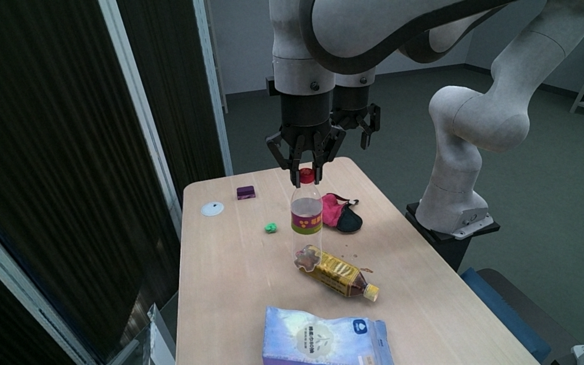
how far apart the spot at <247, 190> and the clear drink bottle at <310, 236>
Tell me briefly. Around 51.7 centimetres, point to point.
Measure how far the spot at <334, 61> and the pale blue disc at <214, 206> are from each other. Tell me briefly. Somewhere around 82.4 centimetres.
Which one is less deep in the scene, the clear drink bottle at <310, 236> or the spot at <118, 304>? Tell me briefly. the clear drink bottle at <310, 236>
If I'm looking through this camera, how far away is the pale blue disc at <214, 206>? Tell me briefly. Estimated at 101.4 centimetres.
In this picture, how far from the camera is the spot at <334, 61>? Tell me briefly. Its depth is about 27.7 centimetres.
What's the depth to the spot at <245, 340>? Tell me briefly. Approximately 63.2 centimetres.
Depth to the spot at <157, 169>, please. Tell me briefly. Approximately 107.9 centimetres.
